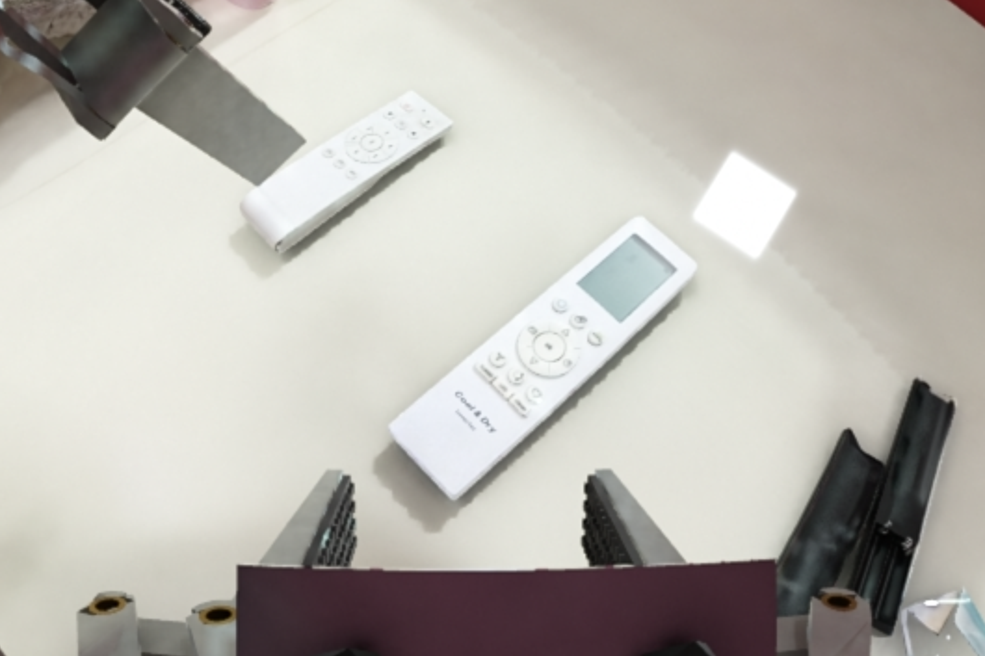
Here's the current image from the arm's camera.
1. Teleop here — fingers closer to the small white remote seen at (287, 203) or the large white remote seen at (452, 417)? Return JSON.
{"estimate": "large white remote"}
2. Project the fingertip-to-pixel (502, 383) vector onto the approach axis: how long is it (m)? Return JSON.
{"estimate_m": 0.18}
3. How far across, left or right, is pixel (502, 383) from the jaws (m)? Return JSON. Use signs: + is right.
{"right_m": 0.02}
